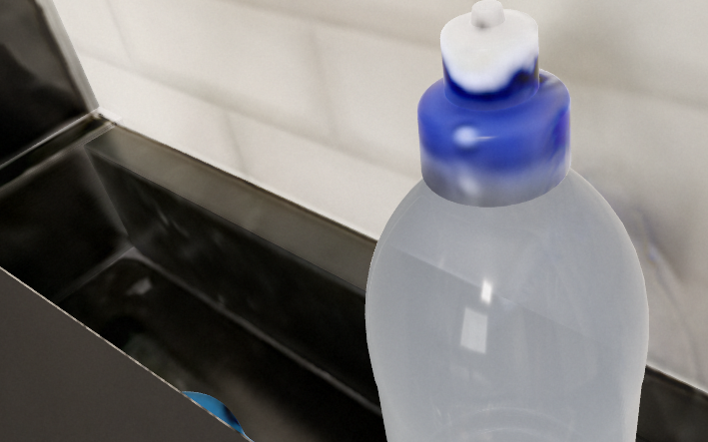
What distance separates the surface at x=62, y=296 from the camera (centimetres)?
45.7 centimeters
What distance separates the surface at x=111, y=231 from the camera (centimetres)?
46.8 centimeters
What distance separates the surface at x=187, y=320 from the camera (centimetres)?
42.6 centimeters
